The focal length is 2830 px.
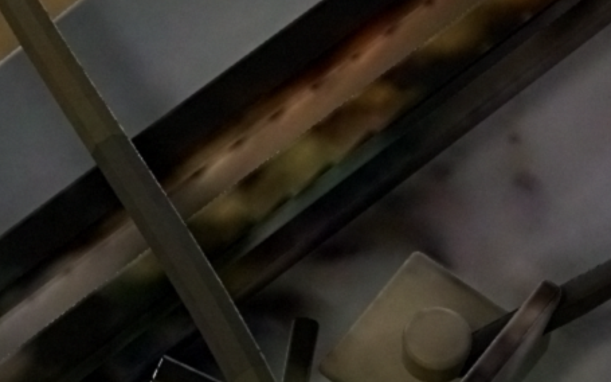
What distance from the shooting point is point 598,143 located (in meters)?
0.382

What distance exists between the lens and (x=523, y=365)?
0.359 m

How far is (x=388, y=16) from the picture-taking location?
14.57 inches

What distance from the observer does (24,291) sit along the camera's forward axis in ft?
1.151

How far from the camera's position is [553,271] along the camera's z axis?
0.373 metres

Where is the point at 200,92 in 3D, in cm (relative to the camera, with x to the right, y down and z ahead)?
(-1.3, -1.3, 36.1)

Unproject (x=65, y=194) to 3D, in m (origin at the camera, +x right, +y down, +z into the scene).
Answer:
(-0.030, 0.000, 0.353)

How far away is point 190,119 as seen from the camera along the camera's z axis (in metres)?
0.359

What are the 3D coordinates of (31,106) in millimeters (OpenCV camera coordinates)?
(-37, -11, 383)

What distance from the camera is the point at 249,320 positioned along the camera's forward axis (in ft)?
1.208

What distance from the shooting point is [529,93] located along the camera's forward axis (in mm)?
386

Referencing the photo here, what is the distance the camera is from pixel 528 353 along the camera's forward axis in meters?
0.358
